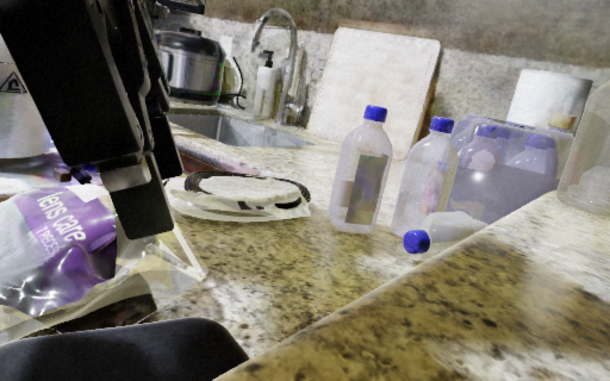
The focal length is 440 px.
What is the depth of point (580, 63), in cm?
104.3
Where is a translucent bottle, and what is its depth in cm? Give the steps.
Pixel: (368, 167)
Edge pixels: (348, 232), (373, 121)
Span in the image = sqrt((373 - 348)^2 + (232 - 121)^2) = 114 px
True span: about 15.8 cm
Distance = focal length * true span / span in the image = 440 * 15.8 / 114 = 61.0 cm
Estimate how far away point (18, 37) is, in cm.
13.4
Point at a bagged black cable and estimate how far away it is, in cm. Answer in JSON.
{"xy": [248, 203], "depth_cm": 58.5}
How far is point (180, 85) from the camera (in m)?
1.586
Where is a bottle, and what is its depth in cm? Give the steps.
Pixel: (417, 181)
Edge pixels: (401, 179), (450, 191)
Span in the image = sqrt((450 - 401)^2 + (191 - 179)^2) = 50 px
True span: about 7.1 cm
Distance = focal length * true span / span in the image = 440 * 7.1 / 50 = 62.5 cm
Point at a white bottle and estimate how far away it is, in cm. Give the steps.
Pixel: (265, 80)
Edge pixels: (262, 120), (269, 50)
Span in the image = sqrt((269 - 262)^2 + (120 - 50)^2) = 70 px
True span: about 24.5 cm
Distance = focal length * true span / span in the image = 440 * 24.5 / 70 = 154.0 cm
